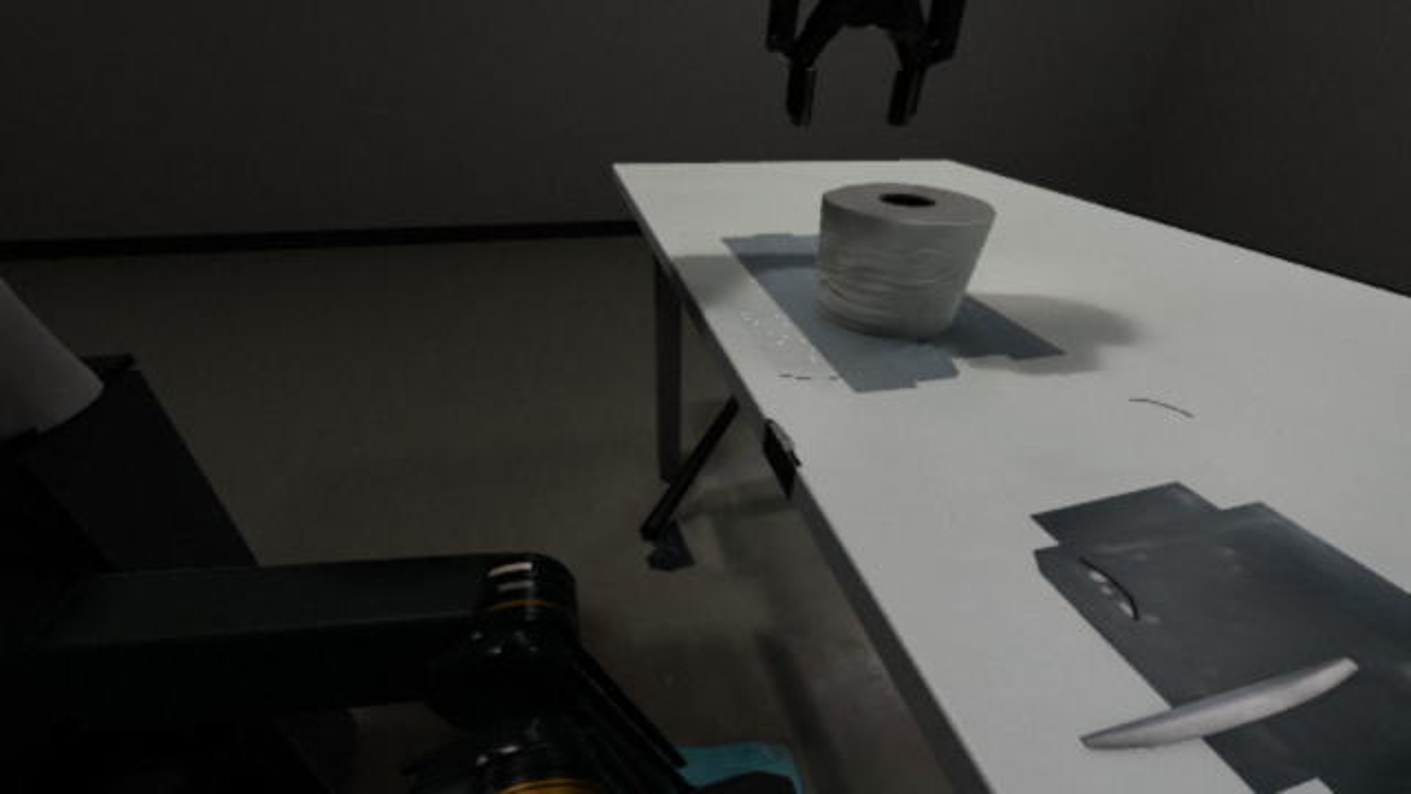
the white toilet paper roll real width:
12.5cm
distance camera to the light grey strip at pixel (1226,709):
20.2cm
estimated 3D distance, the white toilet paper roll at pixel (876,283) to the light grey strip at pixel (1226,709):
31.4cm
